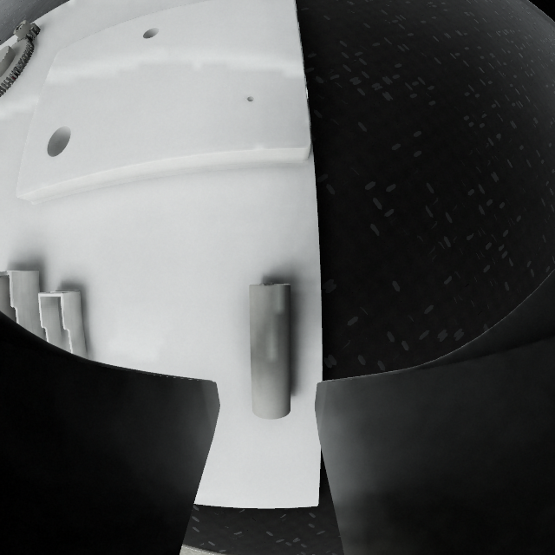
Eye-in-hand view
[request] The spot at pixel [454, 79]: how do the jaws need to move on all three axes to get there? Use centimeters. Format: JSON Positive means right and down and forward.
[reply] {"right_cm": 11, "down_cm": -14, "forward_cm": 8}
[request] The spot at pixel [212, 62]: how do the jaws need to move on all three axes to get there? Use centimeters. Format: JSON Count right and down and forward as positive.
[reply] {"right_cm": -3, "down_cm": -12, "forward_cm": 5}
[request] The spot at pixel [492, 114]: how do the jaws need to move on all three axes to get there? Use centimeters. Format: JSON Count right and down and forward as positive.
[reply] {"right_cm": 14, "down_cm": -12, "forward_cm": 7}
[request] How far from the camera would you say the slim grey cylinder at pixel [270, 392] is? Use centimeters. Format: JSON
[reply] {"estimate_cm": 9}
